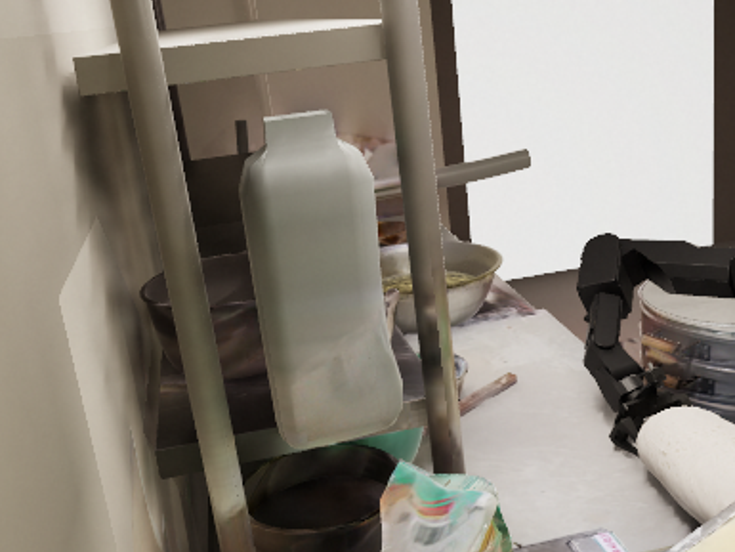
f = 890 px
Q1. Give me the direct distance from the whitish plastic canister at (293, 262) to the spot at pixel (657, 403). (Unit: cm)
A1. I'd say 86.2cm.

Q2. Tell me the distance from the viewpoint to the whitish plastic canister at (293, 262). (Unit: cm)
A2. It's roughly 96.3cm from the lens.

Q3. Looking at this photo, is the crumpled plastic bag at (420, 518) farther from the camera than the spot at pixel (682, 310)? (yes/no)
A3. no

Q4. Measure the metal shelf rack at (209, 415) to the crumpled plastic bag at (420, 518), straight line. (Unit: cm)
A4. Roughly 28.3cm.

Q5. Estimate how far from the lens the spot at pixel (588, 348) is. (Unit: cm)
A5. It's roughly 165.1cm from the lens.

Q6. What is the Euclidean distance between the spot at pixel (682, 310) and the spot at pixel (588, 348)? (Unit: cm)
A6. Looks like 77.8cm.

